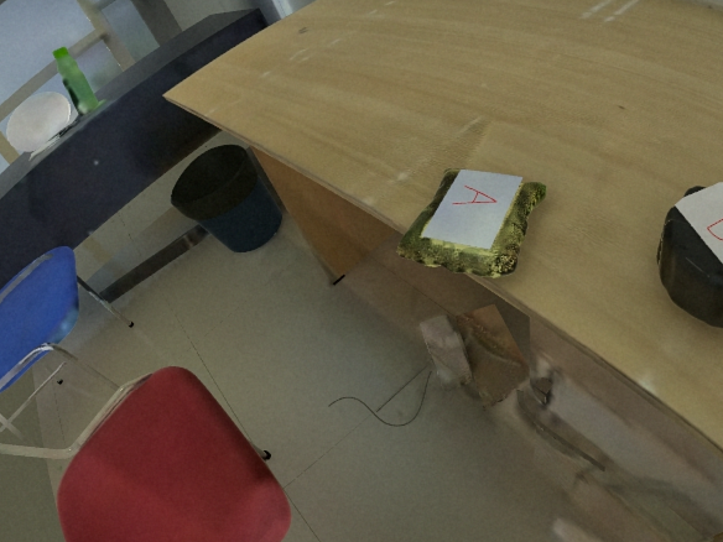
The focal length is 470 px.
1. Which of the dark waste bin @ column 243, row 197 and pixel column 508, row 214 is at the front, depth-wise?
pixel column 508, row 214
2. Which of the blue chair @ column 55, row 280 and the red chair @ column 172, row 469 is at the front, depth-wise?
red chair
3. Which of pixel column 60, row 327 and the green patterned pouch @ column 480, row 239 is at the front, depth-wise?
green patterned pouch @ column 480, row 239
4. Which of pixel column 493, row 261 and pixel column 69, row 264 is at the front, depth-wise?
pixel column 493, row 261
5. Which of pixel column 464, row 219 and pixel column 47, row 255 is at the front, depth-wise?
pixel column 464, row 219
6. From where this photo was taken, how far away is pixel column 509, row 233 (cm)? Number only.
30
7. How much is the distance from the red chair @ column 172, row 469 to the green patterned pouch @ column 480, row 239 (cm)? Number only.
56
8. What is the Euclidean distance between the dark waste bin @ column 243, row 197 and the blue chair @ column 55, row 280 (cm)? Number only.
65
